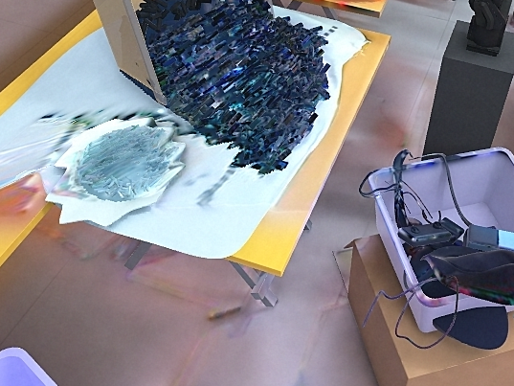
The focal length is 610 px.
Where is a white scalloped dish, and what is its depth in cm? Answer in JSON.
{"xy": [75, 203], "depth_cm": 89.0}
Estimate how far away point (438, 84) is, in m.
1.256
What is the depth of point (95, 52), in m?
1.159
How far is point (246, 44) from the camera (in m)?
1.108
